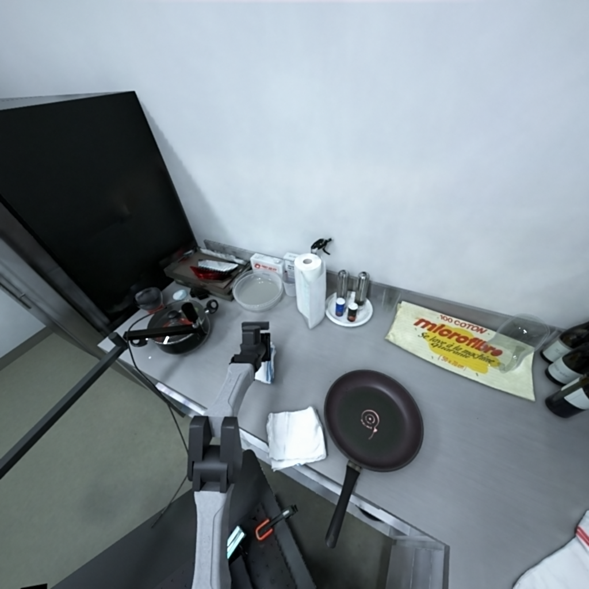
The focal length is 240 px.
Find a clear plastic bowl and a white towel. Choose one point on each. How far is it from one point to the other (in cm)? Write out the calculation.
Clear plastic bowl: at (266, 284), depth ≈ 132.4 cm
White towel: at (297, 434), depth ≈ 80.2 cm
Offset in the image plane ≈ 54.3 cm
Depth offset = 132.4 - 80.2 = 52.2 cm
Distance = sqrt(offset in the image plane^2 + depth offset^2) = sqrt(54.3^2 + 52.2^2) = 75.3 cm
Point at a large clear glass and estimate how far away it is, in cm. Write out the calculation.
Location: (505, 342)
Opposite edges: (490, 366), (538, 317)
Span in the image = sqrt((538 - 490)^2 + (366 - 317)^2) = 69 px
Real span ≈ 23.6 cm
Distance = focal length * real span / span in the image = 240 * 23.6 / 69 = 82.1 cm
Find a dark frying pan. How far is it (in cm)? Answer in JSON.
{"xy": [366, 427], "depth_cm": 81.7}
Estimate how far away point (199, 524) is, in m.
0.45
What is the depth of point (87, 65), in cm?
109.3
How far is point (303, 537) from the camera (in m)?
1.30
